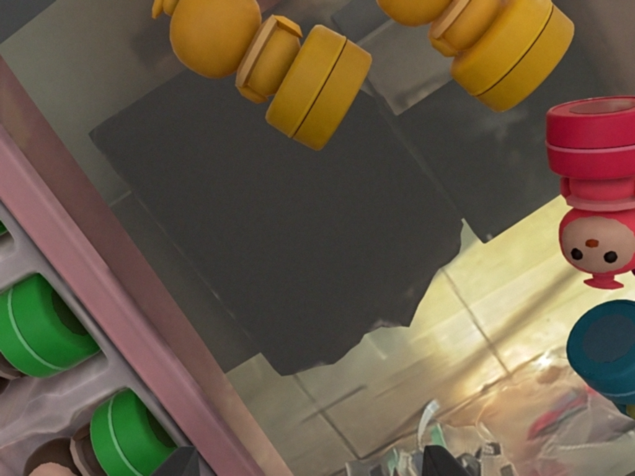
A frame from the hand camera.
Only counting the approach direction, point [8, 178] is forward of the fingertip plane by 3 cm.
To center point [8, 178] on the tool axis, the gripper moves 6 cm to the left and 4 cm up.
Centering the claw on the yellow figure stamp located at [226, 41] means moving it 2 cm to the left and 7 cm up.
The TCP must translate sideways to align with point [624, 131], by 6 cm to the right.
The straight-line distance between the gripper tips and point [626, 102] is 10 cm.
